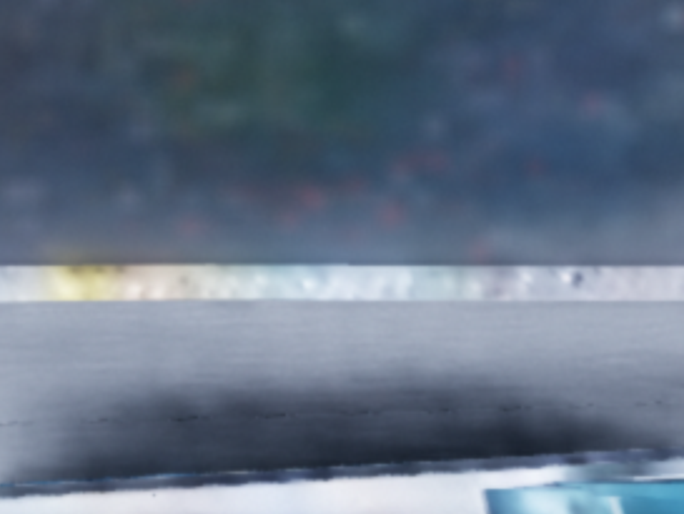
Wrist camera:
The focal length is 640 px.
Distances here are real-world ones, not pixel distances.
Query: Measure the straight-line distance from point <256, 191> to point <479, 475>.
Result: Roughly 4.2 inches
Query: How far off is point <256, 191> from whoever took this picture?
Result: Roughly 7.9 inches
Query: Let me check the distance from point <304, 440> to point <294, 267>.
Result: Roughly 2.8 inches
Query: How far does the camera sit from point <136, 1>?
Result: Roughly 4.1 inches
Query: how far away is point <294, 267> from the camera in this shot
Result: Roughly 11.4 inches
